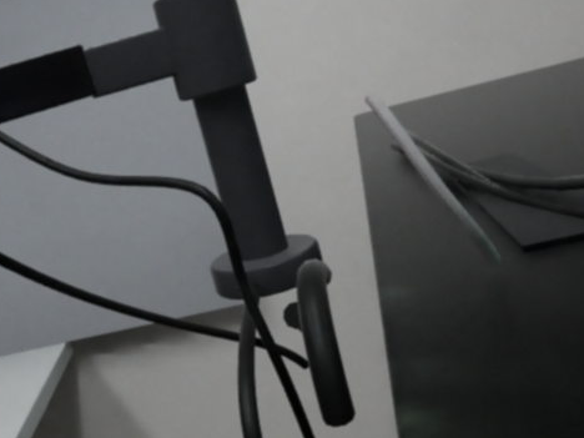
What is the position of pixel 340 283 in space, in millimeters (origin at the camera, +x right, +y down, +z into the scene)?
(68, 96, 1247)

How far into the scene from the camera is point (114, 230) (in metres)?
1.197

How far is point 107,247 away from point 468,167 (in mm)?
815

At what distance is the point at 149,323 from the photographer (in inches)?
48.42

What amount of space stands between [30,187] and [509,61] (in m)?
0.713

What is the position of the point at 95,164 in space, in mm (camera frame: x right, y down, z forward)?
(-292, -81, 1175)

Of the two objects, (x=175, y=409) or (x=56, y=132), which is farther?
(x=175, y=409)

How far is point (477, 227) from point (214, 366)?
3.328 feet

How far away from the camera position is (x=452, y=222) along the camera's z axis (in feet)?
1.393

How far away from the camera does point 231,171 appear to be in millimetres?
389

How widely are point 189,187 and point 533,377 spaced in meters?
0.126

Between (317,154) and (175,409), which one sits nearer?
(317,154)

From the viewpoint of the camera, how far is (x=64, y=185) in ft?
3.881

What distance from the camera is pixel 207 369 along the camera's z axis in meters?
1.284

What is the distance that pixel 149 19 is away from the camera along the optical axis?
3.692ft

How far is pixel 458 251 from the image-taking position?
1.230 feet

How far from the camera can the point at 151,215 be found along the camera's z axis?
1.191 meters

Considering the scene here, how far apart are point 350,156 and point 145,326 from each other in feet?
1.360

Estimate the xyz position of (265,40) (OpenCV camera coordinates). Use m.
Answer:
(-0.040, -0.259, 1.167)

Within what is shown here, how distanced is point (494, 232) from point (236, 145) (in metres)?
0.125
